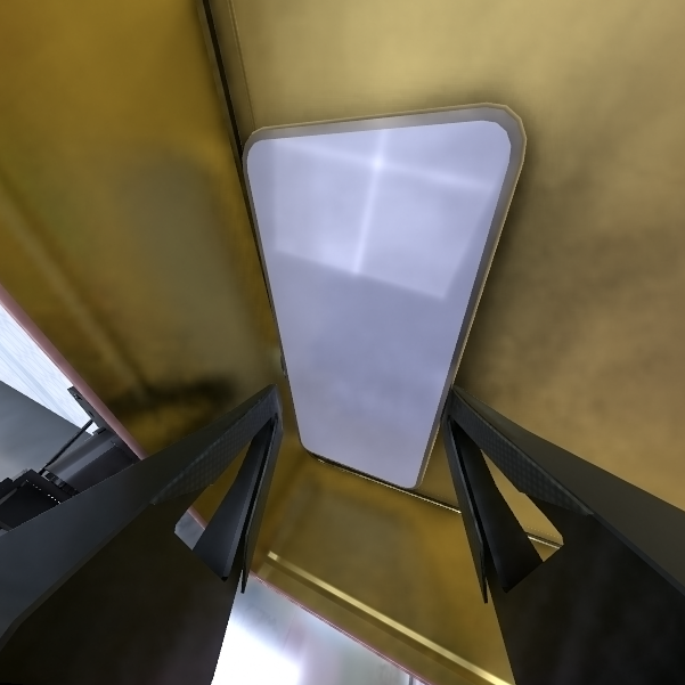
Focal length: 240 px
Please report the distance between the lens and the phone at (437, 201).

about 5.9 centimeters

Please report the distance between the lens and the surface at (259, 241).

about 8.6 centimeters

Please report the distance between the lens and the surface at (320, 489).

about 15.6 centimeters

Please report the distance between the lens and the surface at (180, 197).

about 7.0 centimeters

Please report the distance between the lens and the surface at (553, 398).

about 8.1 centimeters

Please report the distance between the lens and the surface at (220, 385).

about 9.2 centimeters

